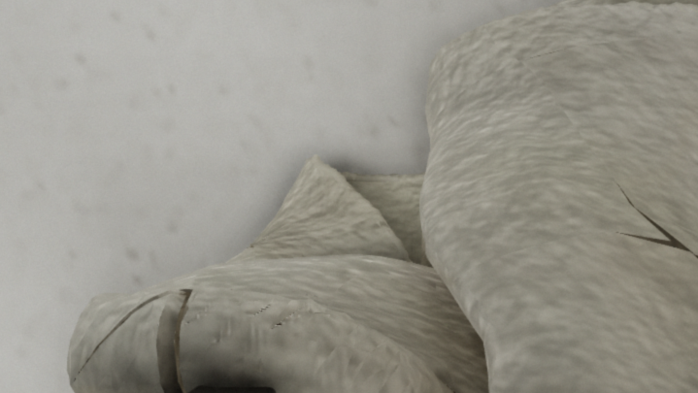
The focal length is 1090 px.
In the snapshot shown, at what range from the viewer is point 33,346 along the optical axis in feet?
0.639

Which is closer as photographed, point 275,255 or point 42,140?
point 275,255

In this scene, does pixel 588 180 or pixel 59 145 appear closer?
pixel 588 180

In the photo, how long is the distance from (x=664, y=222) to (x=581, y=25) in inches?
1.66

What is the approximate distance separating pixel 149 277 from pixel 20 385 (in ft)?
0.096

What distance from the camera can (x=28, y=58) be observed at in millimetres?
210

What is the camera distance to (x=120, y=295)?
11.0 cm

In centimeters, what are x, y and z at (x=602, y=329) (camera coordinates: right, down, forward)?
(2.4, 1.3, 10.5)

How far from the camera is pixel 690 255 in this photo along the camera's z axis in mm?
120

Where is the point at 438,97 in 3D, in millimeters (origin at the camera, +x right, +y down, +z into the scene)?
(13, -15, 160)

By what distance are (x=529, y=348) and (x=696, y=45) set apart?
7.1 centimetres

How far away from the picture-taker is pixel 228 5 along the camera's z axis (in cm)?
21.1

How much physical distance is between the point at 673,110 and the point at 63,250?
11.1cm

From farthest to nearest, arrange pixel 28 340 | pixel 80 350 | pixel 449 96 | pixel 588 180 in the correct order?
1. pixel 28 340
2. pixel 449 96
3. pixel 588 180
4. pixel 80 350

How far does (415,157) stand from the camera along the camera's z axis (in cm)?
20.0

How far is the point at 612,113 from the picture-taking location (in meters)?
0.143

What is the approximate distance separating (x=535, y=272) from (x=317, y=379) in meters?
0.028

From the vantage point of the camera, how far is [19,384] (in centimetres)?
19.3

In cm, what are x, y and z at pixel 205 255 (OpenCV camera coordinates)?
(-2.6, 1.1, 19.8)

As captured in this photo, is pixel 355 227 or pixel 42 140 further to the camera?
pixel 42 140

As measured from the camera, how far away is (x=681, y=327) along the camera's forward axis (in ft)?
0.365

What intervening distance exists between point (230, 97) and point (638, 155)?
0.301ft

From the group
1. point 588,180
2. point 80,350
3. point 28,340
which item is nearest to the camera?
point 80,350
